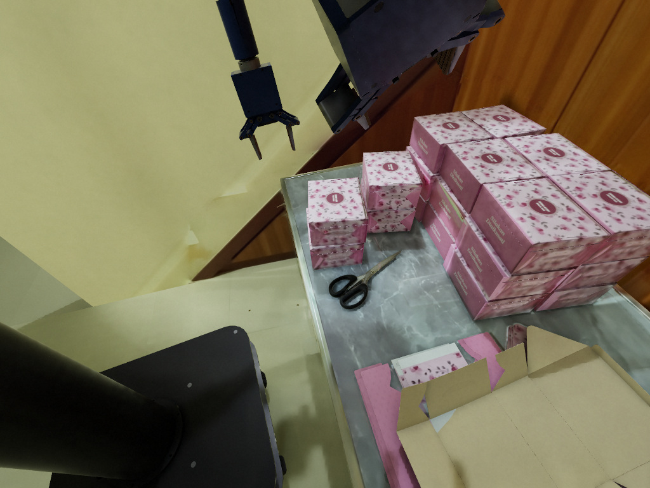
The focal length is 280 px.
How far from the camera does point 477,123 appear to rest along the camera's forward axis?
63.7 cm

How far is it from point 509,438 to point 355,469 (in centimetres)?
23.2

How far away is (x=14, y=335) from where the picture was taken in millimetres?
400

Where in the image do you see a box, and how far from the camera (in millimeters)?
(331, 257), 626 millimeters

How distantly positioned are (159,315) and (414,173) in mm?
1392

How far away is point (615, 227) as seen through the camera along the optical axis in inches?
15.95

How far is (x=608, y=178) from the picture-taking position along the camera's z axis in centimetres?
47.9

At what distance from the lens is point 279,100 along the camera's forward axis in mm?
592

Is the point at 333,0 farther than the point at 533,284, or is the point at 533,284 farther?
the point at 533,284

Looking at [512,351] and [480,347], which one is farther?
[480,347]

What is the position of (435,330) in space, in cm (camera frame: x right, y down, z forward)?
(21.1, 16.6, 53.9)

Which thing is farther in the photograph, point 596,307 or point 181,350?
point 181,350

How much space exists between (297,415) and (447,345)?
2.654ft

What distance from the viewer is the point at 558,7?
620mm

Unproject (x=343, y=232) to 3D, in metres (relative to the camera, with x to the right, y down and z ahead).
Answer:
(0.037, -0.024, 0.577)

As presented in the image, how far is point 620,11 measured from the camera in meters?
0.521

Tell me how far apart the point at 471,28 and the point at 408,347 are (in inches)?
18.68

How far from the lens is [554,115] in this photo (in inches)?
26.78
